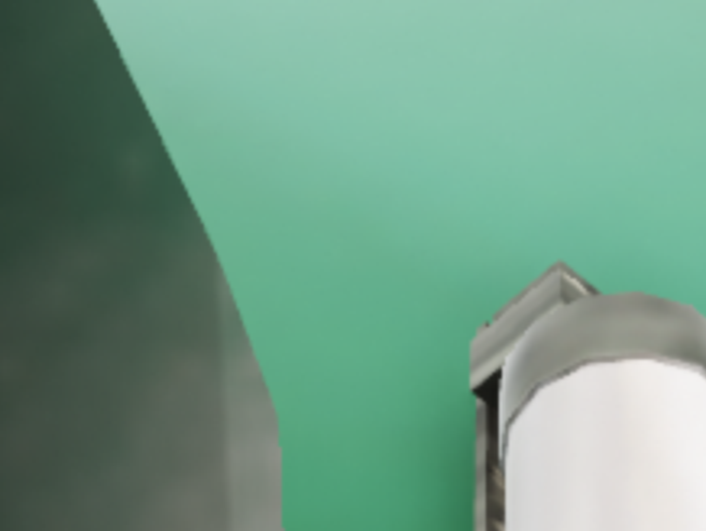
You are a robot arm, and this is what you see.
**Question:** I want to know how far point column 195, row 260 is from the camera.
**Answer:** 0.064 m

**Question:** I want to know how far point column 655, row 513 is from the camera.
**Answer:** 0.100 m

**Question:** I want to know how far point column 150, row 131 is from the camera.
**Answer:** 0.057 m

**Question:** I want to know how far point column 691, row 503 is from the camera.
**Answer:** 0.101 m

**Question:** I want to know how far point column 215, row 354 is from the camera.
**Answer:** 0.067 m

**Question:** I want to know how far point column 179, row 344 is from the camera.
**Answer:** 0.062 m

